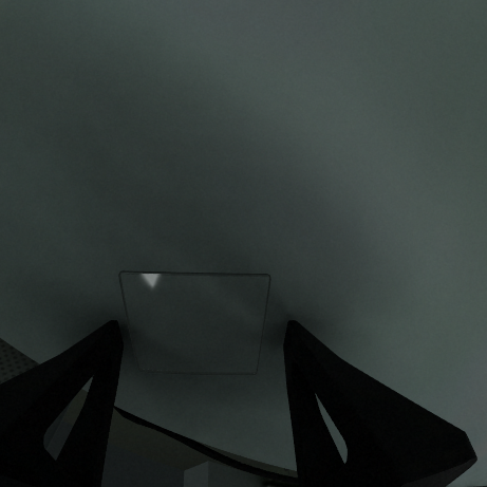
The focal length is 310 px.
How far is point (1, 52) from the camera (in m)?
0.06
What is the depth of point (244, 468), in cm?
17.3
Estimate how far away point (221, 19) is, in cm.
6.4
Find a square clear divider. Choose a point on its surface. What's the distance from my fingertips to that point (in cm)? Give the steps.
Where the fingertips would meet: at (201, 335), depth ≈ 11.4 cm
Square clear divider: at (158, 311), depth ≈ 10.7 cm
Forward = object depth - fingertip depth = 10.7 - 11.4 = -0.7 cm
Right of the fingertips ≈ -1.4 cm
Down from the fingertips ≈ -1.0 cm
Total distance = √(forward² + right² + down²) = √((-0.7)² + (-1.4)² + (-1.0)²) = 1.9 cm
